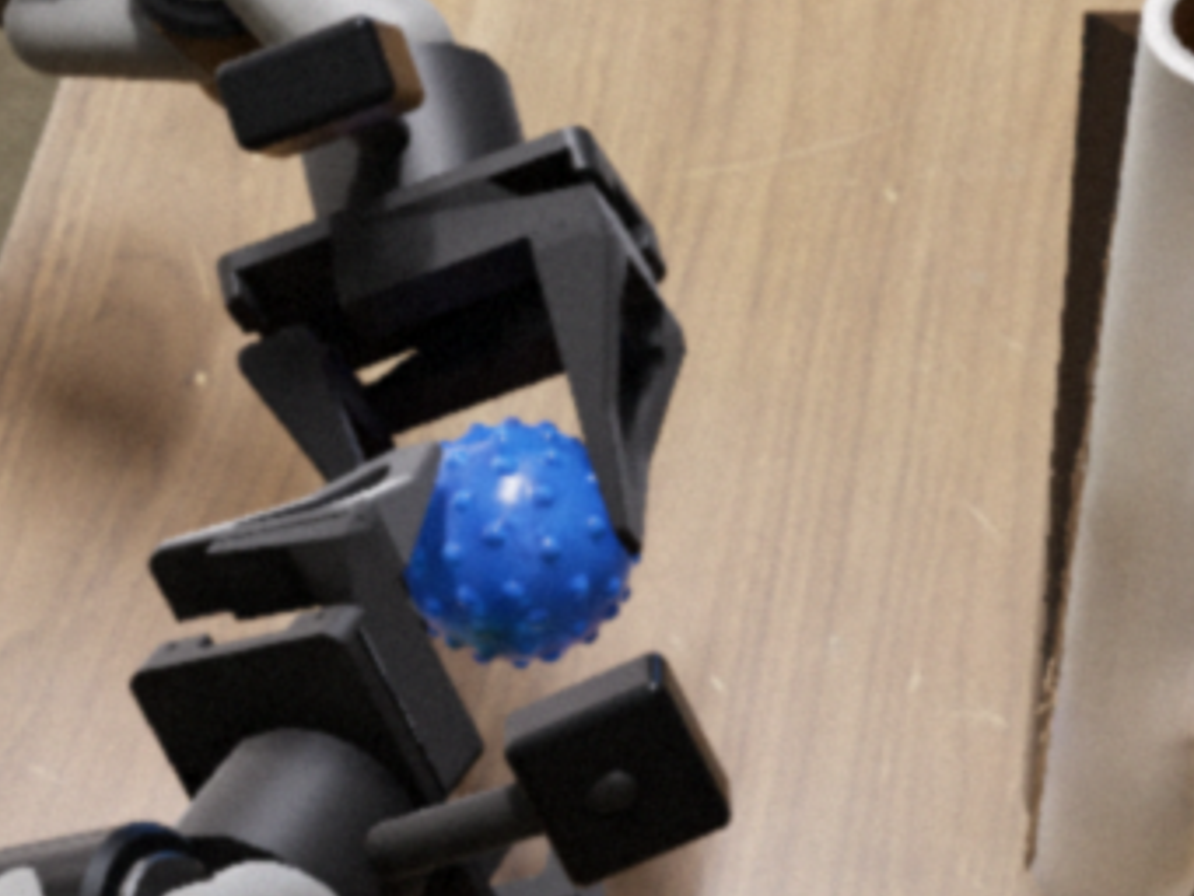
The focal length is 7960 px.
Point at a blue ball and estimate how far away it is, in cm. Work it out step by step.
Position in the image: (530, 533)
Opposite edges: (458, 441), (564, 654)
Size in pixels = √((564 − 458)² + (654 − 441)²) = 238 px
Physical size ≈ 6.0 cm
Distance from the camera = focal length × physical size ÷ size in pixels = 7960 × 6.0 ÷ 238 = 200.7 cm
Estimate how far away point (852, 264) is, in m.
2.264
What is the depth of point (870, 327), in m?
2.247
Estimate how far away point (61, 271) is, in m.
2.229
